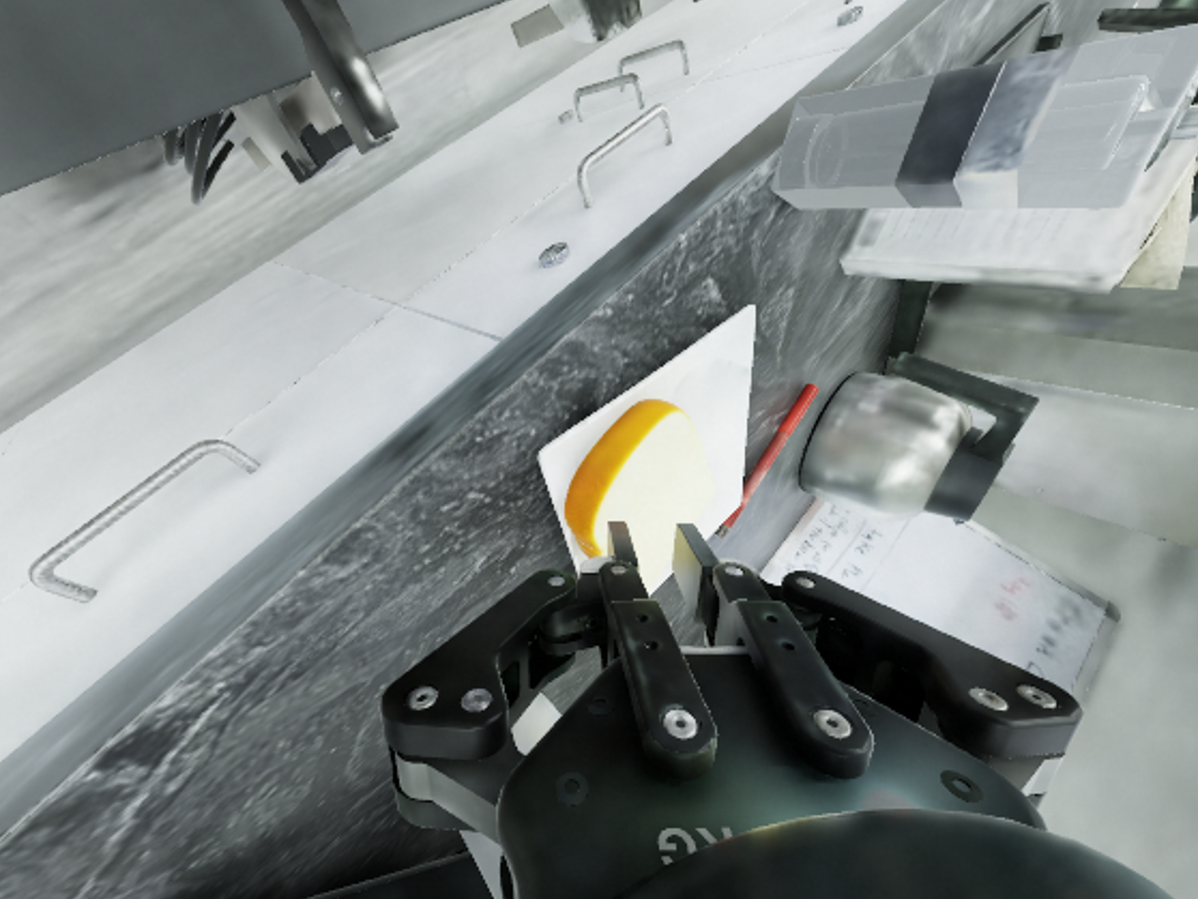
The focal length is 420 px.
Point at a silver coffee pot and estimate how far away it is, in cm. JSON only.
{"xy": [915, 470], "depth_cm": 42.8}
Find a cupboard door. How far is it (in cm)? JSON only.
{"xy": [265, 342], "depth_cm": 40.8}
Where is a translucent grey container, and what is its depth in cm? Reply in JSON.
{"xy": [932, 134], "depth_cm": 20.2}
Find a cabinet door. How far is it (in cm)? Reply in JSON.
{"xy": [696, 52], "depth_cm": 53.8}
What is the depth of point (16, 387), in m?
0.635
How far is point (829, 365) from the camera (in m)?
0.447
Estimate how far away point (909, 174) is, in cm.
21.1
